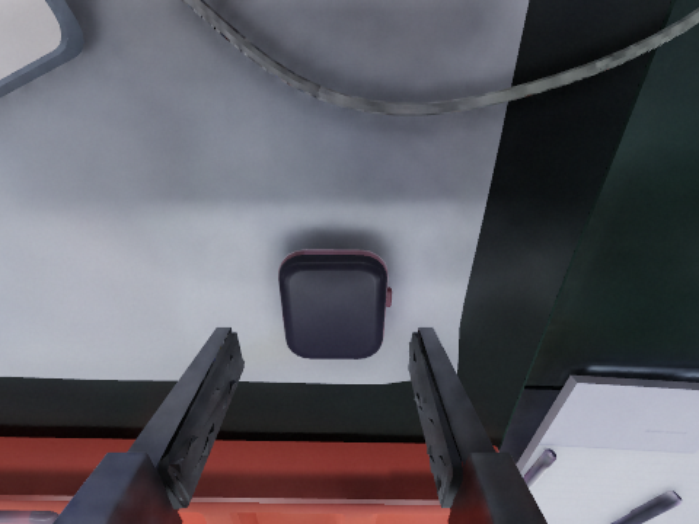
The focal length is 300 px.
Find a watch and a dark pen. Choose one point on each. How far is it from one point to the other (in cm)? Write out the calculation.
Watch: pixel (340, 286), depth ≈ 9.9 cm
Dark pen: pixel (644, 515), depth ≈ 26.8 cm
Gap across the image ≈ 35.0 cm
Depth gap = 26.8 − 9.9 = 16.9 cm
Total distance = √(gap across the image² + depth gap²) = √(35.0² + 16.9²) = 38.9 cm
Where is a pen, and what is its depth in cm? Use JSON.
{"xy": [543, 459], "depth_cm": 23.3}
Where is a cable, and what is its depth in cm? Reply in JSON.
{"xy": [366, 104], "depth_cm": 8.2}
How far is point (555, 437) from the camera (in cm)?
22.9
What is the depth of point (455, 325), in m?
0.122
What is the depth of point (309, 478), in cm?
14.5
